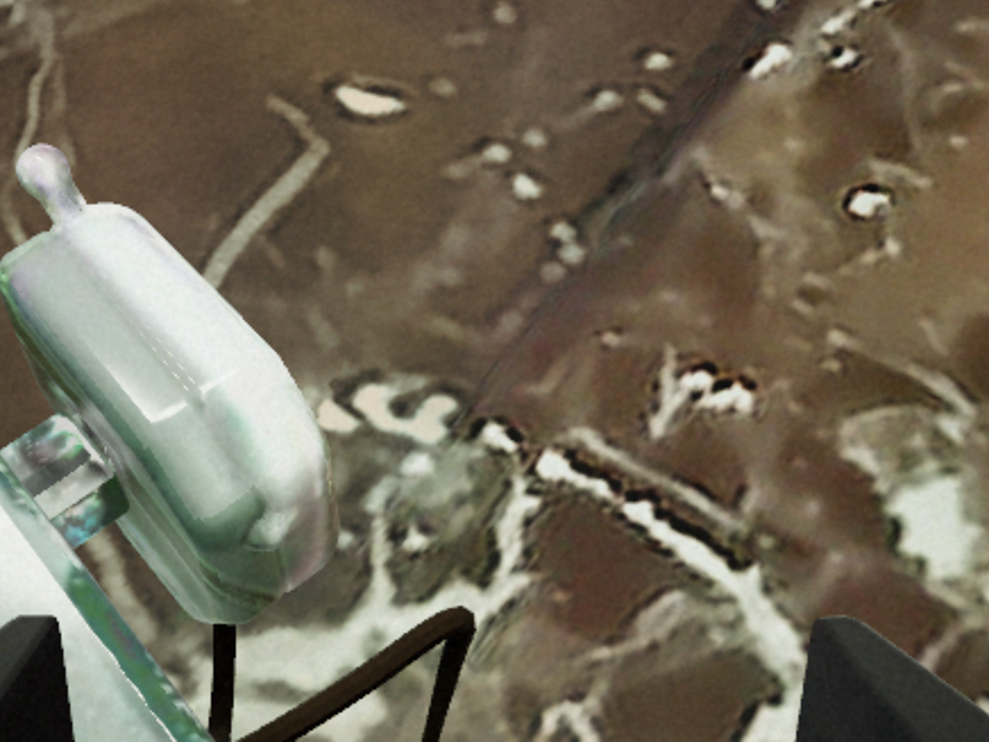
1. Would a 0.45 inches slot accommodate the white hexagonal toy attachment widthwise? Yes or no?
No.
